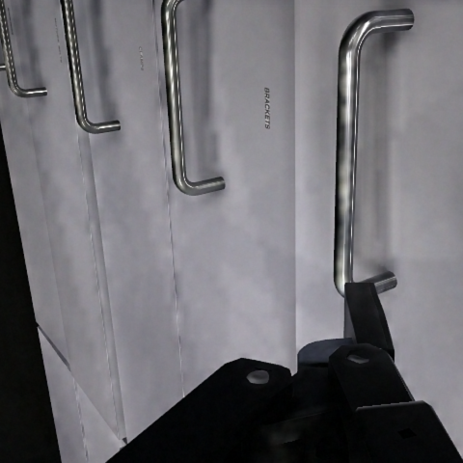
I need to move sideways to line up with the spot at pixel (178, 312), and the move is 117 millimetres left.
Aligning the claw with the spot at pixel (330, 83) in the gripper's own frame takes 20 millimetres left and 46 millimetres up.
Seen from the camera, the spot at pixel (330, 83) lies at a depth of 272 millimetres.
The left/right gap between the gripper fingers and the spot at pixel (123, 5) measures 143 millimetres left.
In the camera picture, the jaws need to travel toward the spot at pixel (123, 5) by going up.
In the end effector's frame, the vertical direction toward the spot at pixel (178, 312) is down.
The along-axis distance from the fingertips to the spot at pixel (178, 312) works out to 275 millimetres.
